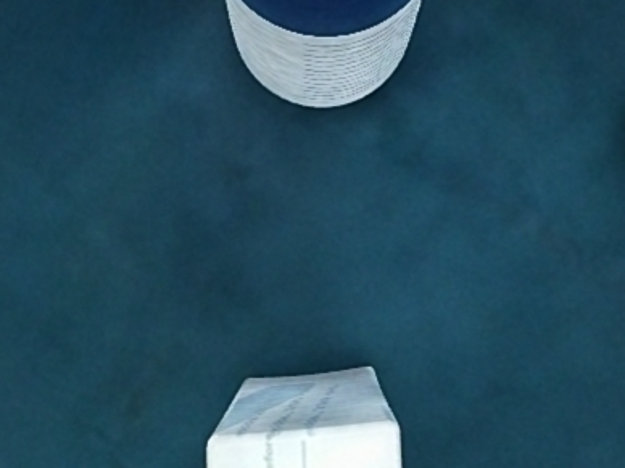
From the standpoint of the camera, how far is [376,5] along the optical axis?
20.7 cm

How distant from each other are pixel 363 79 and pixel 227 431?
10.7 cm

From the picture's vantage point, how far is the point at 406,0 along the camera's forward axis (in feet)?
0.725

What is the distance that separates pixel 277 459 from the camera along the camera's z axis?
22.5 cm

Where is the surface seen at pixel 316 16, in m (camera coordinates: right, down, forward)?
(0.001, -0.040, 0.208)

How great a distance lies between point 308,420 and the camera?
0.236 metres

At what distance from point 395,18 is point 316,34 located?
19mm

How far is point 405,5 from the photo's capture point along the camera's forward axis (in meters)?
0.227

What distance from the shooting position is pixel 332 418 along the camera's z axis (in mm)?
235

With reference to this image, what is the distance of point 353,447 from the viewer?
22.5 centimetres

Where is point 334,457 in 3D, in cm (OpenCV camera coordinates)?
(0.4, 4.6, 22.5)

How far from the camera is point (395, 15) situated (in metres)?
0.230

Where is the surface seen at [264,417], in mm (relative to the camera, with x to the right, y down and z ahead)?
(-11, 41, 247)

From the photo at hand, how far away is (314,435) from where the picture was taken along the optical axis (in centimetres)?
22.5
